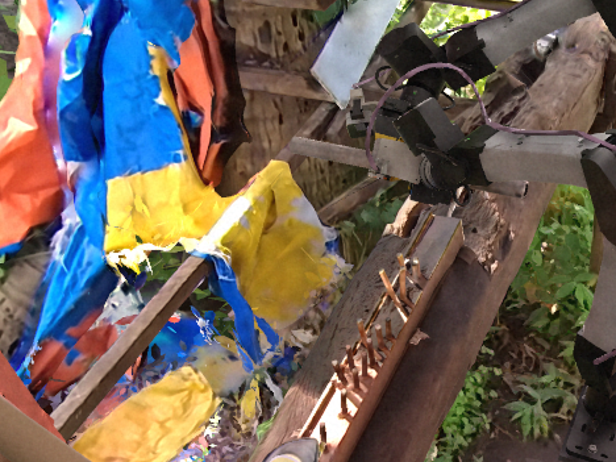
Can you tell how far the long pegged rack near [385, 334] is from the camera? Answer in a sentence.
The z-distance from the camera to the long pegged rack near [385, 334] is 1.69 m.

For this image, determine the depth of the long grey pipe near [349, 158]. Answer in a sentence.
In this image, the depth of the long grey pipe near [349, 158] is roughly 1.80 m.

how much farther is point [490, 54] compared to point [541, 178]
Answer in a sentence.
Depth-wise, point [490, 54] exceeds point [541, 178] by 0.33 m.

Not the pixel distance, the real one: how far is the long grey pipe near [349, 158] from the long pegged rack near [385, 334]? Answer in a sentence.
Between the long grey pipe near [349, 158] and the long pegged rack near [385, 334], the distance is 0.29 m.

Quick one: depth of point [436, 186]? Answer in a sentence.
The range from the camera to point [436, 186] is 1.60 m.

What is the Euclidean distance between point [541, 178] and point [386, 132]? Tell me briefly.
Straight-line distance, point [541, 178] to point [386, 132]: 0.36 m.

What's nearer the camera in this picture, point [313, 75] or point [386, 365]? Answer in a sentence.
For point [313, 75] versus point [386, 365], closer to the camera is point [386, 365].

